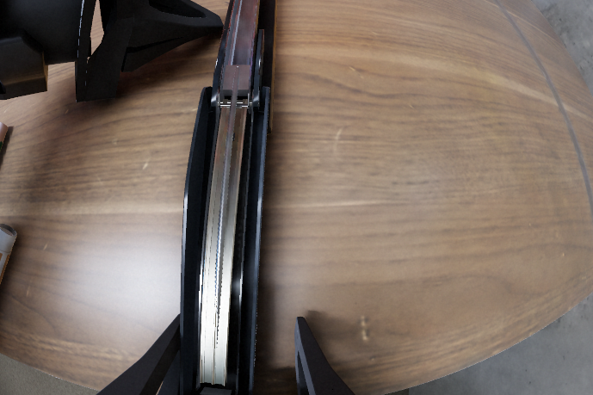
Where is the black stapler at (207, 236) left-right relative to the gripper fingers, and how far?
1.1 centimeters left
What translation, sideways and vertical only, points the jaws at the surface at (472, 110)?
17.0 centimeters right / 8.6 centimeters up
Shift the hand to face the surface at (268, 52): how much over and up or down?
1.3 centimeters right / 10.9 centimeters up
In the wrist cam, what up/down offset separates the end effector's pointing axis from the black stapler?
4.2 centimeters up
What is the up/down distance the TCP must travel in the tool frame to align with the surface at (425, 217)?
2.9 centimeters up
